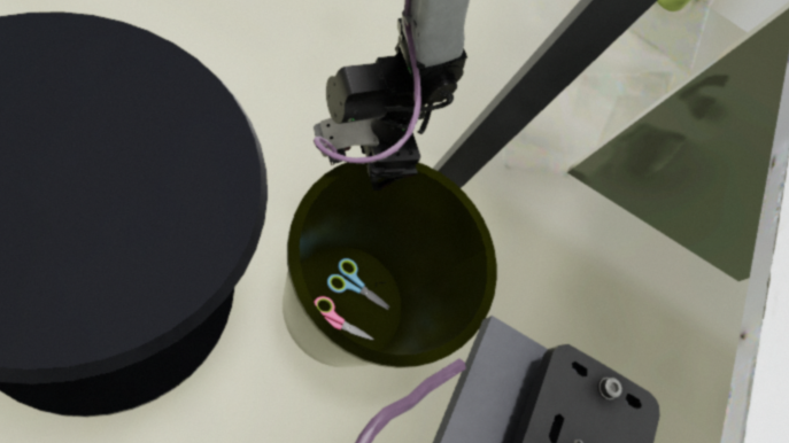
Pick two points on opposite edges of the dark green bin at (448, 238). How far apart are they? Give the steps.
Actual size ≈ 29.9 cm
Opposite edges: (287, 265), (497, 265)
Size in pixels = 497 - 287 = 210 px
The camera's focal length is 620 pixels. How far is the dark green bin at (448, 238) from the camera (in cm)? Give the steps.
Depth = focal length * actual size / size in pixels = 620 * 29.9 / 210 = 88.3 cm
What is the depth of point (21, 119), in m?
0.611
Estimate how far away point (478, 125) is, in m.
1.008
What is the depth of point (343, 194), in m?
0.935
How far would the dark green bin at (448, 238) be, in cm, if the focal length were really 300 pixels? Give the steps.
Depth = focal length * actual size / size in pixels = 300 * 29.9 / 210 = 42.7 cm
